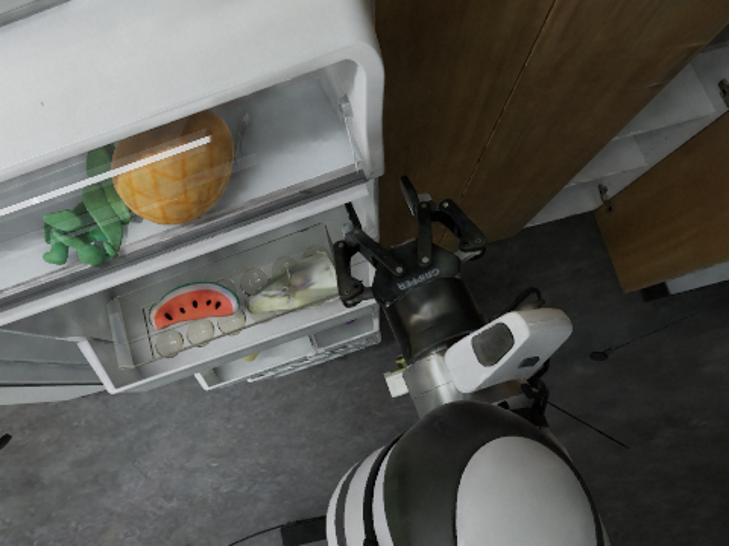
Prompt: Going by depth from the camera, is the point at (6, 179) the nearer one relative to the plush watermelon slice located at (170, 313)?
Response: Yes.

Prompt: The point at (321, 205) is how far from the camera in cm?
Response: 35.2

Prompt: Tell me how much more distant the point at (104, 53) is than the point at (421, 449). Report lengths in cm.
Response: 4.7

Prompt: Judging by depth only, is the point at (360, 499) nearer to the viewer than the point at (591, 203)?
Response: Yes.

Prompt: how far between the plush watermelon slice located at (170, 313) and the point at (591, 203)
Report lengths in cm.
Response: 170.5

